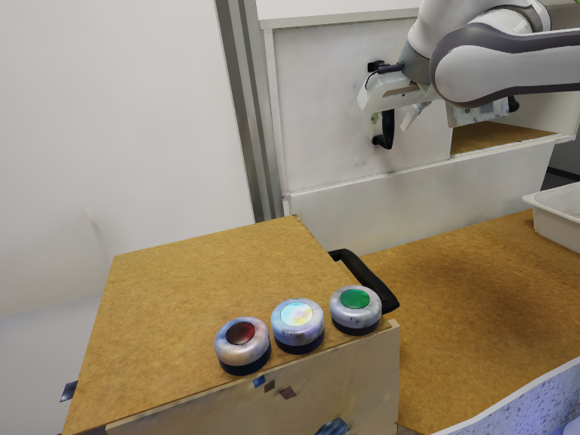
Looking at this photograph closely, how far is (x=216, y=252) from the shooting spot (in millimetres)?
693

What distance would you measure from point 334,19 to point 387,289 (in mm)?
569

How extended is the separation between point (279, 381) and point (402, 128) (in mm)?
582

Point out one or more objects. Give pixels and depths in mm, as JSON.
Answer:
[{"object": "green-topped button", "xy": [356, 318], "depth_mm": 428}]

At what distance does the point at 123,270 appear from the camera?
26.62 inches

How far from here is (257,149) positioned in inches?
28.94

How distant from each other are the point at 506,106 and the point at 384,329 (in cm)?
41.2

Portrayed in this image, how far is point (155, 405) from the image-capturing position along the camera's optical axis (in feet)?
1.274

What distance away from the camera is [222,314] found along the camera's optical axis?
1.696 ft

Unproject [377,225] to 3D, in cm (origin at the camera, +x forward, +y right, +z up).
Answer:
(94.4, 25.5, -2.3)

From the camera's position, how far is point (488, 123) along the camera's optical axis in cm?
129.1

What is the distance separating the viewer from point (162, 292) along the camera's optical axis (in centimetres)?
59.0

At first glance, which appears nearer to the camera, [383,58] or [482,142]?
[383,58]

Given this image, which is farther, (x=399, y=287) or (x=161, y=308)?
(x=399, y=287)

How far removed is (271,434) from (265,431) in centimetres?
1.3

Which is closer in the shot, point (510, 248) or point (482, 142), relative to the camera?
point (510, 248)

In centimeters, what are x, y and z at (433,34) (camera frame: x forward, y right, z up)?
(48.6, 21.4, 27.3)

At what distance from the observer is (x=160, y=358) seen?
0.453 meters
